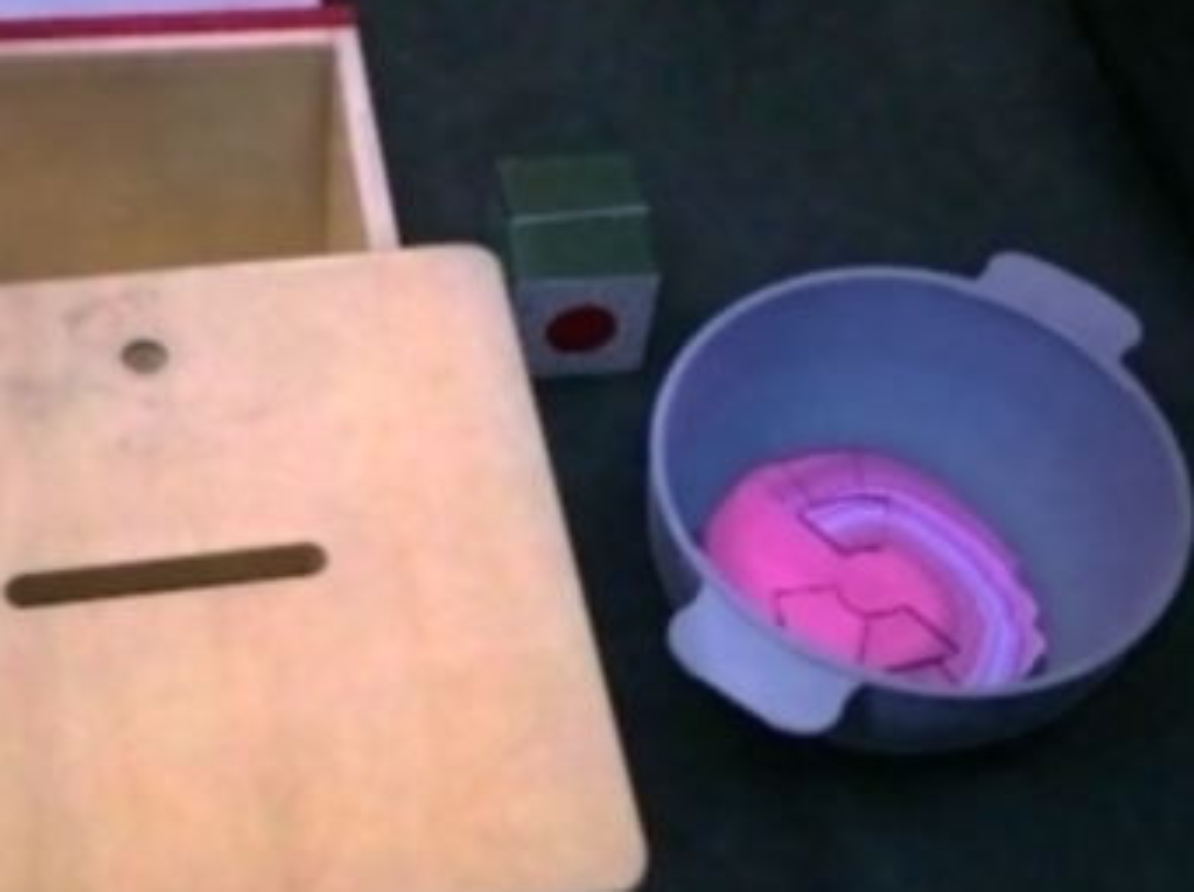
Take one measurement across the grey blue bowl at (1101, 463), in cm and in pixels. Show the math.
True size ≈ 12.4 cm
Edges: (652, 533), (1190, 480)
Size in the image = √((1190 - 652)² + (533 - 480)²) = 541 px
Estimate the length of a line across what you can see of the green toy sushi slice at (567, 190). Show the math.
True size ≈ 4.0 cm
Edges: (486, 214), (636, 171)
Size in the image = √((636 - 486)² + (214 - 171)²) = 156 px
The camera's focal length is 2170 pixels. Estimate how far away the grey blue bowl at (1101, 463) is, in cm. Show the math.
Distance from the camera = focal length · true size / size in the image = 2170 · 12.4 / 541 = 49.7 cm
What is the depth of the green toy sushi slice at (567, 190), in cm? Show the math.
Distance from the camera = focal length · true size / size in the image = 2170 · 4.0 / 156 = 55.6 cm
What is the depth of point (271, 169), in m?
0.519
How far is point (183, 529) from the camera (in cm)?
39.8
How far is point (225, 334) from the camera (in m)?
0.424
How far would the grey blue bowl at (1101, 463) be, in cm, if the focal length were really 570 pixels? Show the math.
Distance from the camera = focal length · true size / size in the image = 570 · 12.4 / 541 = 13.1 cm
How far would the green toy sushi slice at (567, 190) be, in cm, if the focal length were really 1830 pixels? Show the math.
Distance from the camera = focal length · true size / size in the image = 1830 · 4.0 / 156 = 46.9 cm
